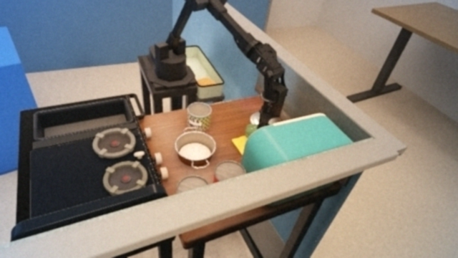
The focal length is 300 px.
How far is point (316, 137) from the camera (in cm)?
62.4
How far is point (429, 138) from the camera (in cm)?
207.1
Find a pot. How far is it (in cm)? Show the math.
Pixel: (202, 149)
Endpoints: (176, 139), (212, 156)
Apparent size = sqrt((212 - 176)^2 + (156 - 139)^2) = 40 px
Real size: about 10.1 cm
Distance = focal length * real size / apparent size = 300 * 10.1 / 40 = 75.8 cm
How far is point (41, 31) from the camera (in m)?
1.97
